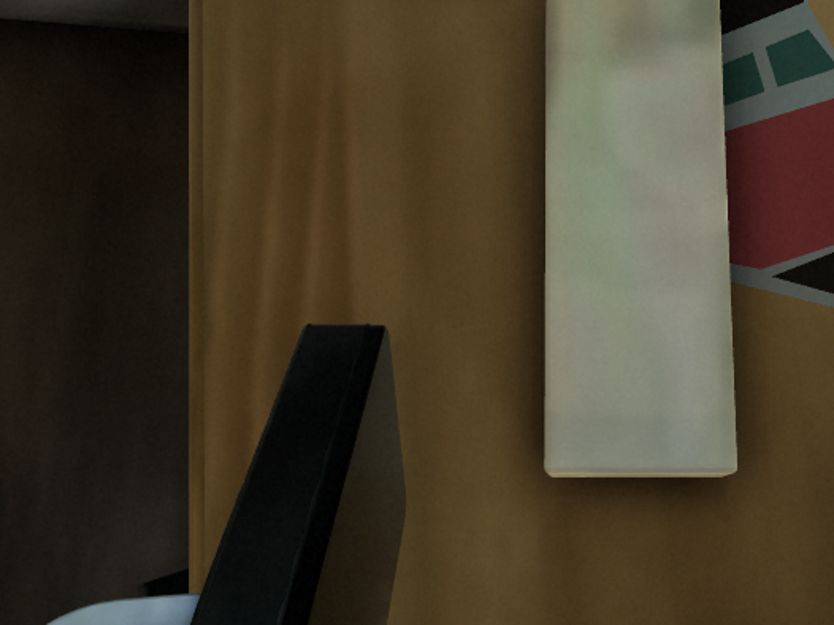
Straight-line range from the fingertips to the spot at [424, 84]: 3.4 in.
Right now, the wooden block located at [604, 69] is 2.7 in from the gripper tips.
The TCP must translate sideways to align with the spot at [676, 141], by 0.4 in to the right.
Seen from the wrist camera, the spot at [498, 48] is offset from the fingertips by 0.6 in to the left.
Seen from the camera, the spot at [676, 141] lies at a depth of 5.7 in.
